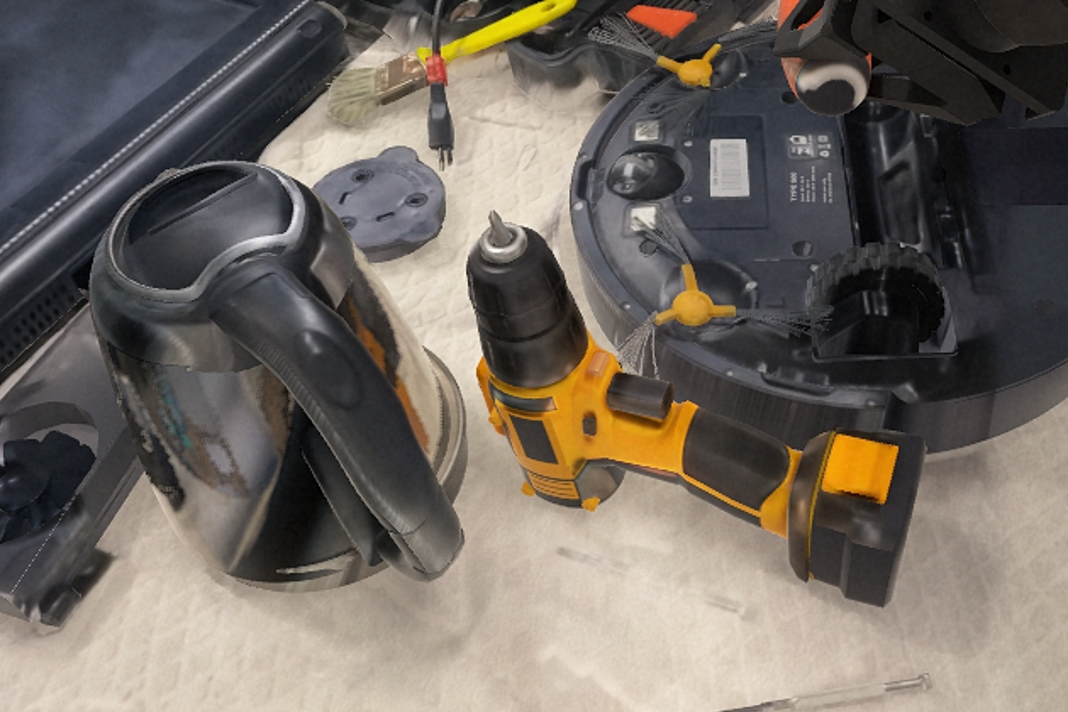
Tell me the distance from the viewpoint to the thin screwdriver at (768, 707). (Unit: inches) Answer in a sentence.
The distance between the camera and the thin screwdriver at (768, 707) comes out to 19.0 in.
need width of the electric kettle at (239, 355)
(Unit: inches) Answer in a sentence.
The width across the electric kettle at (239, 355) works out to 5.3 in.
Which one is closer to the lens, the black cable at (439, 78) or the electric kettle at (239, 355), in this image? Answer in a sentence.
Checking the black cable at (439, 78) against the electric kettle at (239, 355), the one with less depth is the electric kettle.
